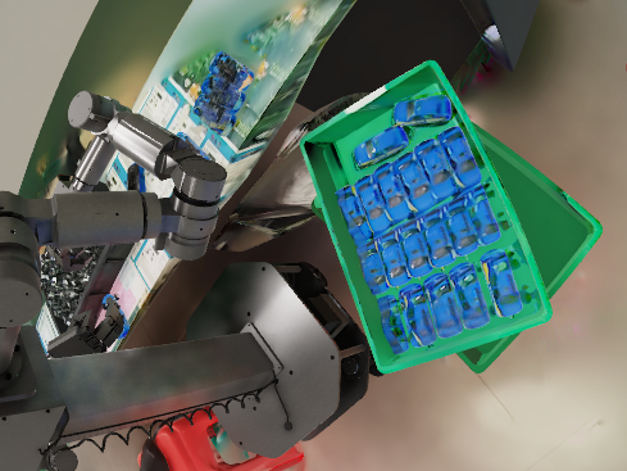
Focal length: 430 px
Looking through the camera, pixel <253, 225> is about 113 cm away.
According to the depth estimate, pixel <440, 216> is 86 cm from the camera.
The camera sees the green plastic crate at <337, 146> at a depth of 101 cm.
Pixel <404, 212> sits 90 cm from the camera.
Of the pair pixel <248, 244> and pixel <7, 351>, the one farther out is pixel <248, 244>.
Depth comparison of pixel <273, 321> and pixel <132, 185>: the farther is pixel <273, 321>.
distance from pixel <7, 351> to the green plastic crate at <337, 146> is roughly 81 cm
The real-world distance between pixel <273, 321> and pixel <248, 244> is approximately 24 cm.
